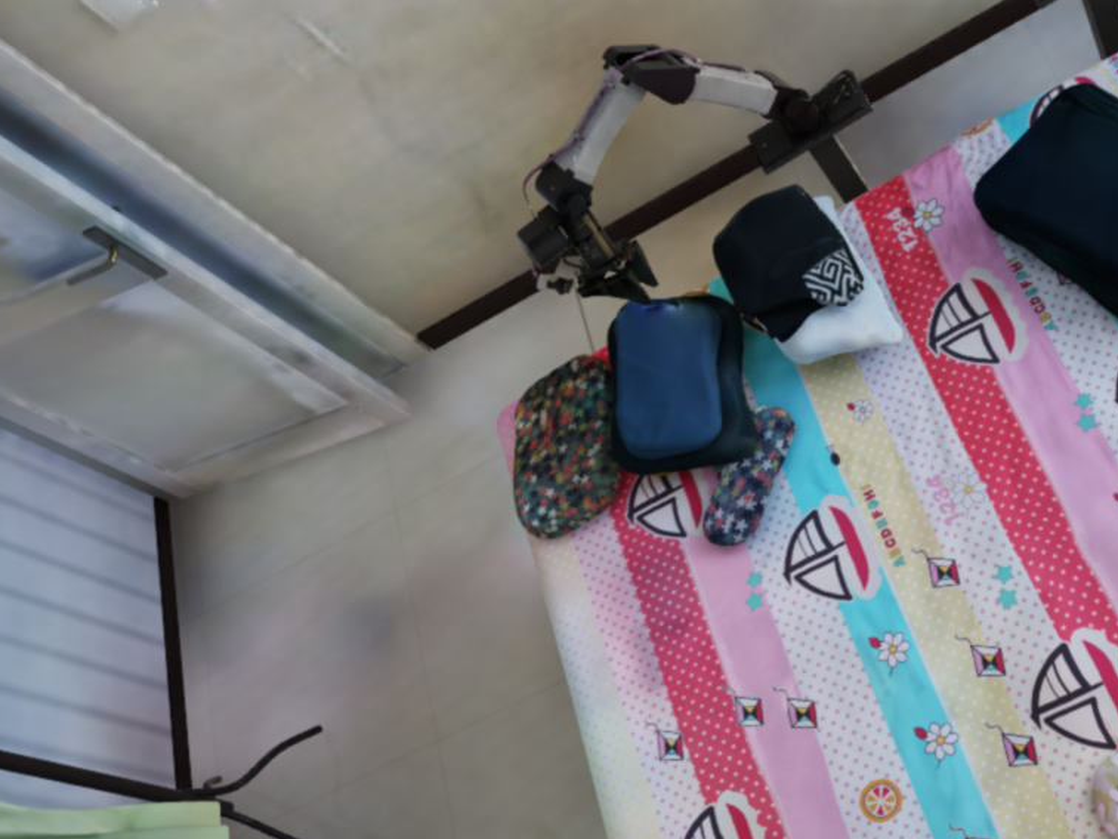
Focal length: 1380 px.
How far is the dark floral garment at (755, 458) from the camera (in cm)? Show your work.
Physical size ≈ 25.1 cm
Edge pixels: (721, 545), (776, 407)
Apparent size = √((776 − 721)² + (545 − 407)²) = 149 px
Distance = focal length × physical size / apparent size = 1380 × 25.1 / 149 = 232.5 cm
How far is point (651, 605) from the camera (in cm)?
230.9
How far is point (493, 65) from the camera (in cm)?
277.9
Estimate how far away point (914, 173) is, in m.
2.40
